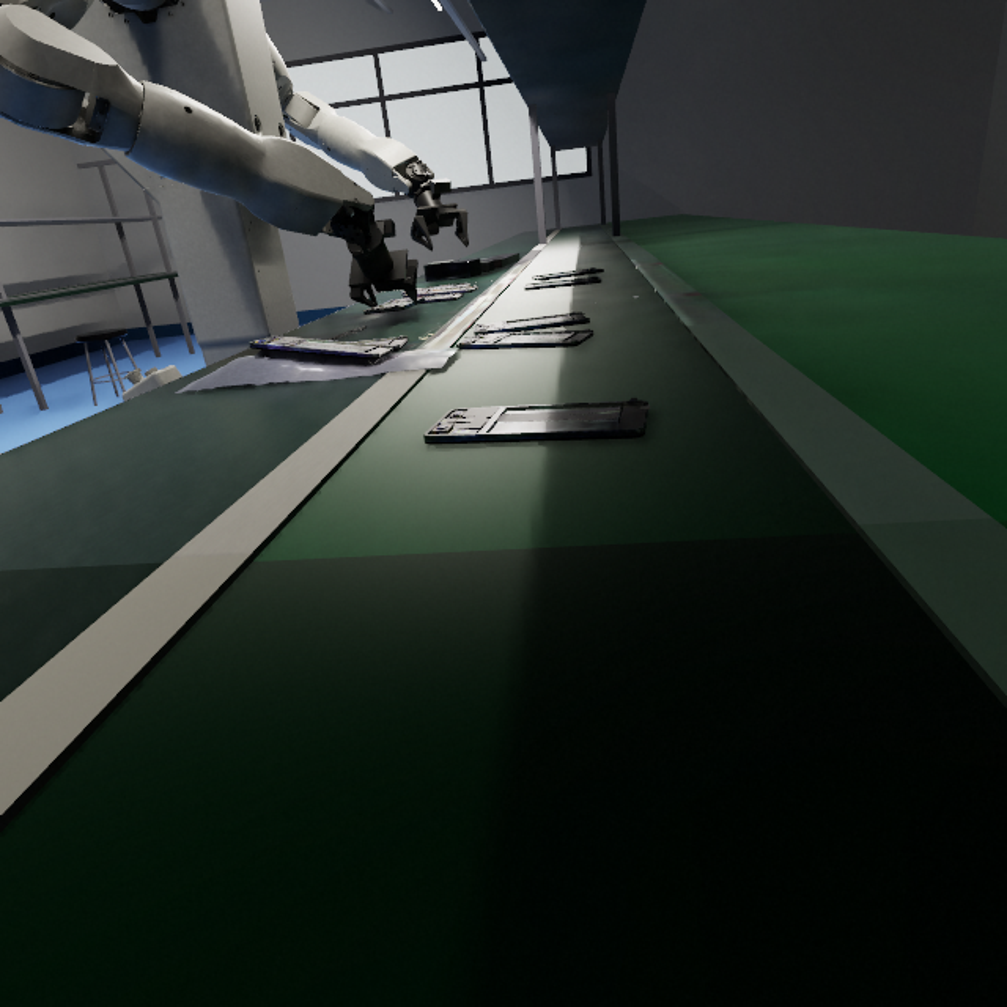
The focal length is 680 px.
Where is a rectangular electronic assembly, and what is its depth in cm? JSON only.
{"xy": [466, 425], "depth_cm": 52.7}
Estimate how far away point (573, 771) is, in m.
0.20
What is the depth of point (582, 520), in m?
0.36
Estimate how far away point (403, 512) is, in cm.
39.9
